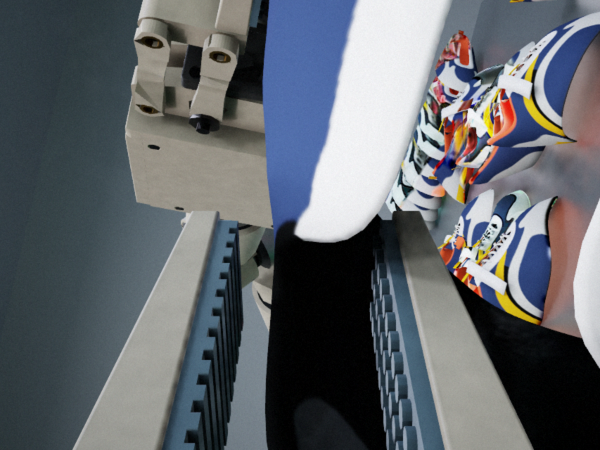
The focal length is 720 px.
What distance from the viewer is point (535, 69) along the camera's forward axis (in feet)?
3.182

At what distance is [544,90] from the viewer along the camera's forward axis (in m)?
0.947

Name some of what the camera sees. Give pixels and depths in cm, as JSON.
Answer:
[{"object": "orange lined shoe", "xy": [533, 105], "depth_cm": 96.7}]

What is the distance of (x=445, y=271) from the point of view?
9.4cm

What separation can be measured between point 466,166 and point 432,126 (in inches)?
22.37

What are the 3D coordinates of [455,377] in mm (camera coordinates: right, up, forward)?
(16, -16, 75)

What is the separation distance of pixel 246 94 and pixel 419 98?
0.468 ft

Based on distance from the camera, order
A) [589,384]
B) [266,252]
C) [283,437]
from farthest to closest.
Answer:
[266,252] → [589,384] → [283,437]

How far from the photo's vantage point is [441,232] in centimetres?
191.9

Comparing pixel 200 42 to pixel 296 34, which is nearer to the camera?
pixel 296 34

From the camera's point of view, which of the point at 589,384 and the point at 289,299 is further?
the point at 589,384

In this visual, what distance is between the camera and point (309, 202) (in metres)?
0.099

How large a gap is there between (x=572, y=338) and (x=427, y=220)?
1833 millimetres

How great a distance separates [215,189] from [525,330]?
0.485ft

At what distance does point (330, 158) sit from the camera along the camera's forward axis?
0.317 ft

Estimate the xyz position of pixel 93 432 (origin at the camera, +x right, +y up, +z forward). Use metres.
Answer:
(-0.020, -0.020, 0.068)

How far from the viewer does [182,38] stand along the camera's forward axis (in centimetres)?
19.8

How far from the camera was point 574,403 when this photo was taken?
0.145 meters
